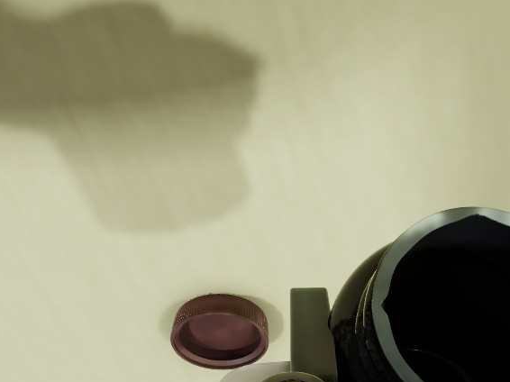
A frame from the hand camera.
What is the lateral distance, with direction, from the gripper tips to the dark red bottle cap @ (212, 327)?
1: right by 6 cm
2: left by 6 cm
2
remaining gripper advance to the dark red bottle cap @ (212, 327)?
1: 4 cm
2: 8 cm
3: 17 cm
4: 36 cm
3
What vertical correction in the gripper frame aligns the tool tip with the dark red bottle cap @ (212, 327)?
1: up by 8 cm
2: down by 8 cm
2
